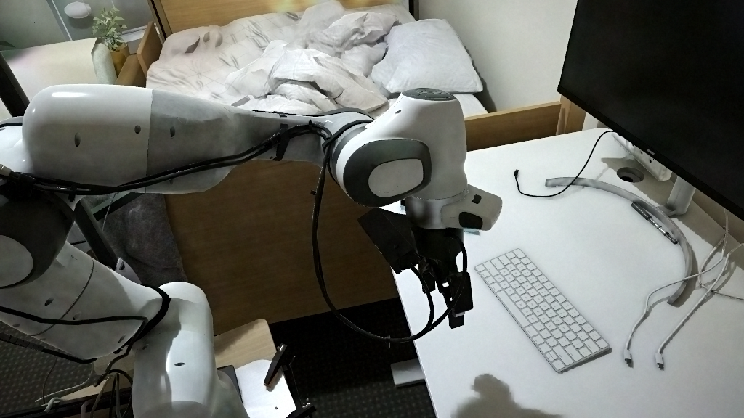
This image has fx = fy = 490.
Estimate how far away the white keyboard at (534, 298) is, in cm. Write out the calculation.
Real size ≈ 27.3 cm
Edges: (500, 255), (584, 360)
Size in pixels = √((584 − 500)² + (360 − 255)²) = 134 px
Depth = focal length × real size / size in pixels = 490 × 27.3 / 134 = 99.8 cm
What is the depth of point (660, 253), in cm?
105.1
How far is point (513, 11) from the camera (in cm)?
196.9
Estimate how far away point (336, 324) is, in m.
2.111
